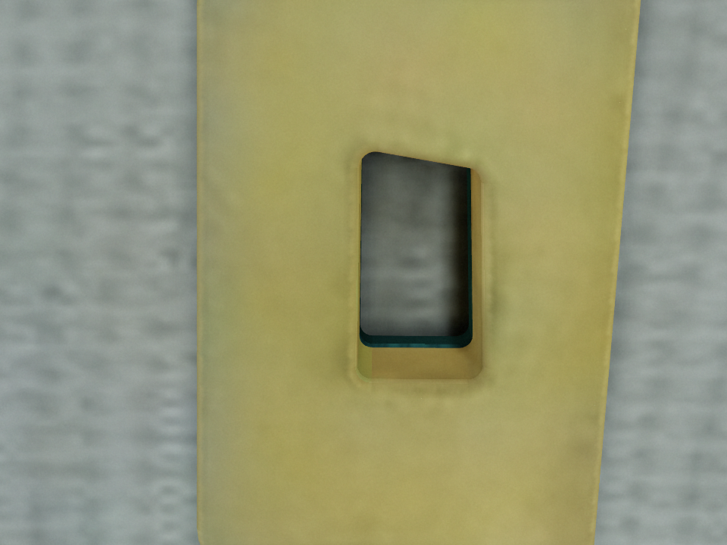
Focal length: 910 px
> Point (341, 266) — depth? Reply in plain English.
The z-distance from the camera to point (341, 266) is 151 mm.
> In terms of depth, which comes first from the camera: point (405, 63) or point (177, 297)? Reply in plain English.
Of point (405, 63) and point (177, 297), nearest the camera position is point (405, 63).
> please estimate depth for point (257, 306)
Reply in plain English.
From the lens, point (257, 306) is about 153 mm away.
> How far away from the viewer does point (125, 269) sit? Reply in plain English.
Seen from the camera, point (125, 269) lies at a depth of 182 mm.
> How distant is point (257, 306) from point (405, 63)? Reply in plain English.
Straight-line distance, point (405, 63) to point (257, 306): 47 mm.
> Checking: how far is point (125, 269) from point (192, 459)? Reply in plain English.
A straight line from point (125, 269) to point (192, 459) would be 43 mm long.
